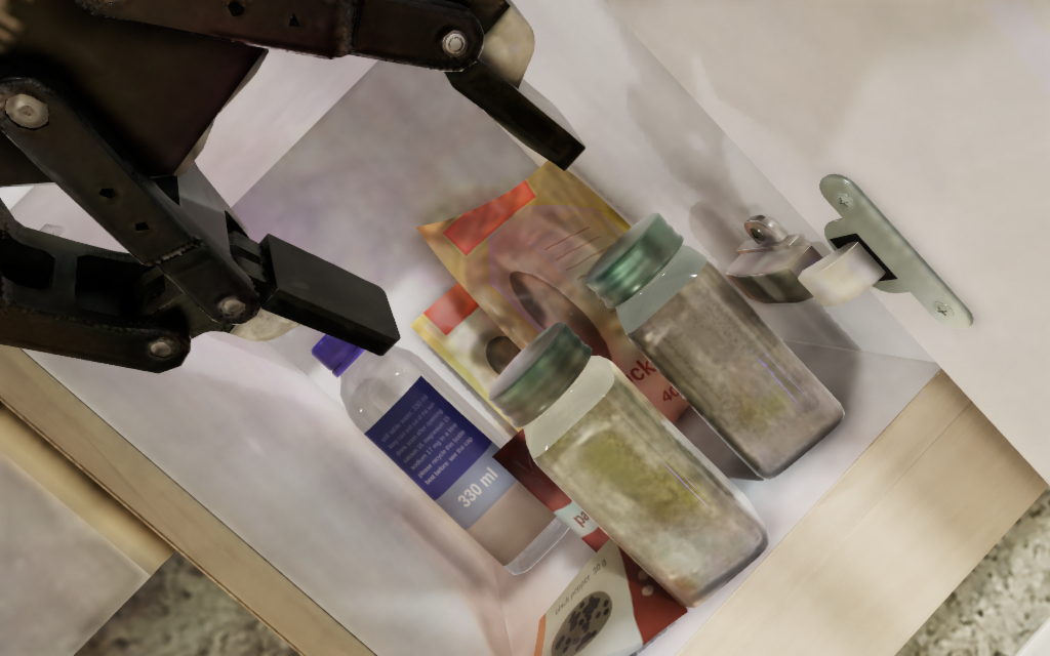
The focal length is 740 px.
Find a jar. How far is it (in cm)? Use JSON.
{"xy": [694, 532], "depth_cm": 27.8}
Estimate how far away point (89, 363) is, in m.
0.27
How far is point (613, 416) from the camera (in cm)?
26.9
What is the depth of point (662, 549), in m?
0.28
